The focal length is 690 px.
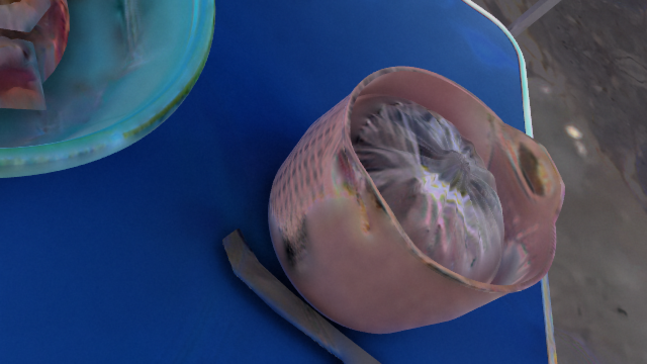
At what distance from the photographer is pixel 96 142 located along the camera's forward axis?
334 millimetres

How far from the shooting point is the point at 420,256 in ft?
1.268

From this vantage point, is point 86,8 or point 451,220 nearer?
point 451,220

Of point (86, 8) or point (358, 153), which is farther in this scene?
point (86, 8)

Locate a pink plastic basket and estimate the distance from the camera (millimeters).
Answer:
(365,239), 403 millimeters

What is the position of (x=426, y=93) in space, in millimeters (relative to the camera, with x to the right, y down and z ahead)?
(76, -66, 513)

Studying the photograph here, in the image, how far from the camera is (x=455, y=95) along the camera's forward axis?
51.2 cm

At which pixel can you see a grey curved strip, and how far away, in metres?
(254, 269), 0.454 metres

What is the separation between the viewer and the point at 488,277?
0.466 m

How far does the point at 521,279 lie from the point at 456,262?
50mm

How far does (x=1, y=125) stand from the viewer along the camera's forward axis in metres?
0.402

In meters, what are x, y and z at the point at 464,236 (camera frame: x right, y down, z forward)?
(0.090, 0.034, 0.440)

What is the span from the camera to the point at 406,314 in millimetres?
436

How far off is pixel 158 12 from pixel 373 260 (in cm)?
21.1

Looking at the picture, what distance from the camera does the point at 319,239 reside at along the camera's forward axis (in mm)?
427

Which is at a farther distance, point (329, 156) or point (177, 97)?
point (329, 156)

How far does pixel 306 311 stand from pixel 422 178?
0.119 metres

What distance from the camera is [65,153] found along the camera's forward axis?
321 mm

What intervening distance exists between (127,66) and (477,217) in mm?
246
